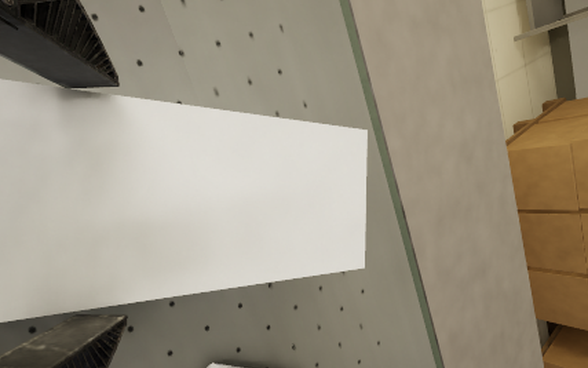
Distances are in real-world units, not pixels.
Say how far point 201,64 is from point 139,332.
247 millimeters
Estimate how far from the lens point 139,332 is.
278 millimeters
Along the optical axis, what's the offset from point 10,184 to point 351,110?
317 millimeters
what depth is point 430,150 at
553 millimeters
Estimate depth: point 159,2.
307 millimeters
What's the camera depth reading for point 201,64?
329 millimeters
